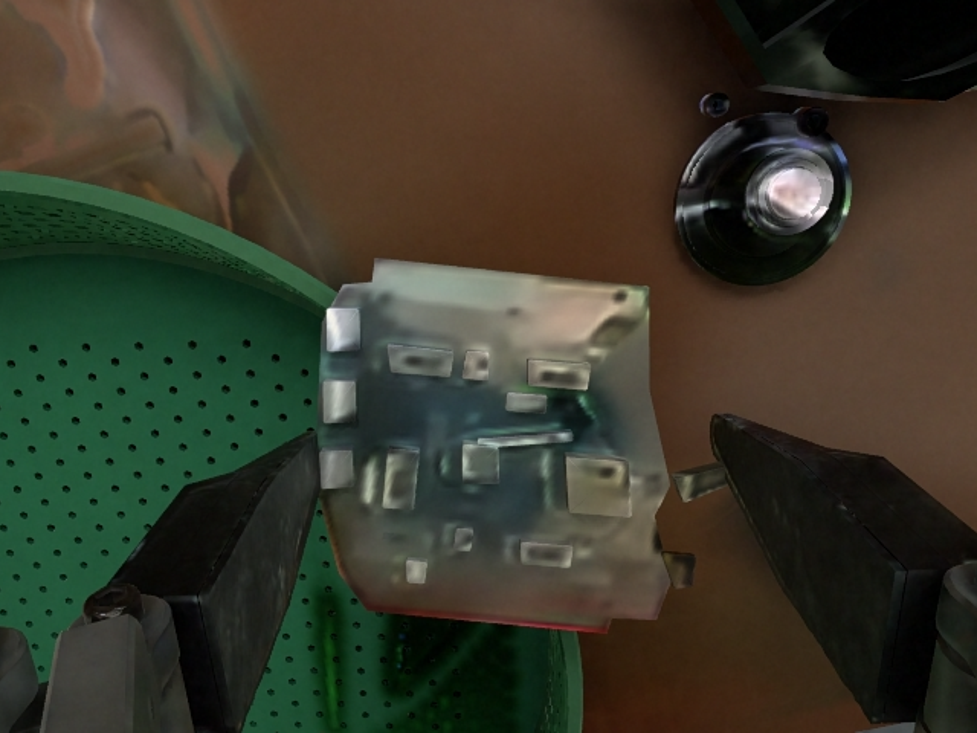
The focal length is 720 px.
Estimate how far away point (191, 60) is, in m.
0.18
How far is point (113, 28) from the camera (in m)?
0.18
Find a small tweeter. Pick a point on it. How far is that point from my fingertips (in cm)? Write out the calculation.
Where the fingertips would meet: pixel (515, 427), depth ≈ 14.0 cm
Small tweeter: pixel (786, 185), depth ≈ 17.3 cm
Forward = object depth − fingertip depth = 17.3 − 14.0 = 3.3 cm
Right of the fingertips ≈ 6.8 cm
Down from the fingertips ≈ -5.5 cm
Total distance = √(forward² + right² + down²) = √(3.3² + 6.8² + (-5.5)²) = 9.3 cm
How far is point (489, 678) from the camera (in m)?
0.23
